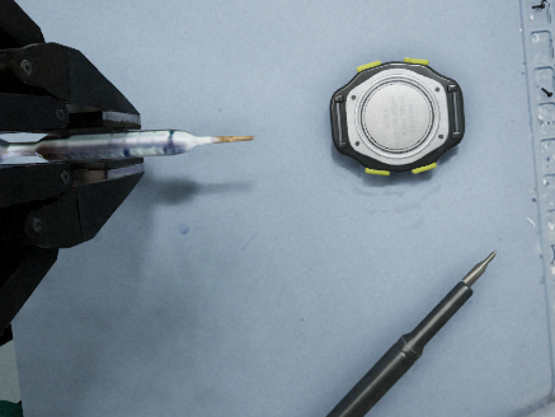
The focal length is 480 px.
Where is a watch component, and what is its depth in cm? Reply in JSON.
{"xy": [381, 113], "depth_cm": 17.3}
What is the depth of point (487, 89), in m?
0.18
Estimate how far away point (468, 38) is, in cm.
18.0
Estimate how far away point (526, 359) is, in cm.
18.5
